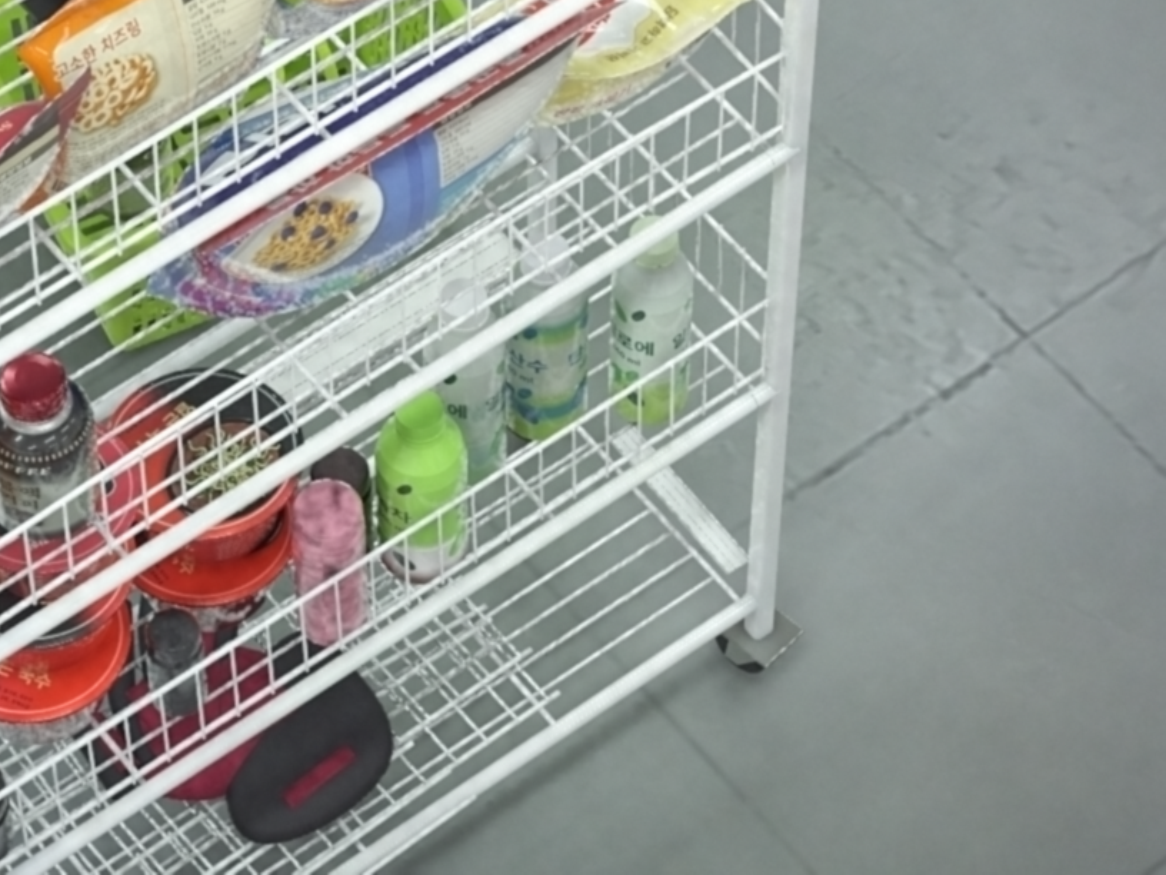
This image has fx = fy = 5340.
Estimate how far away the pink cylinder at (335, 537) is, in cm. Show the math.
Real size: about 4.6 cm
Edges: (291, 540), (365, 536)
Size in pixels = sqrt((365 - 291)^2 + (540 - 536)^2) = 74 px
Distance = focal length * real size / size in pixels = 5340 * 4.6 / 74 = 331.9 cm
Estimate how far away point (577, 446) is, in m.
3.931
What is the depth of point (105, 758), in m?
3.607
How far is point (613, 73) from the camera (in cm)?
316.0
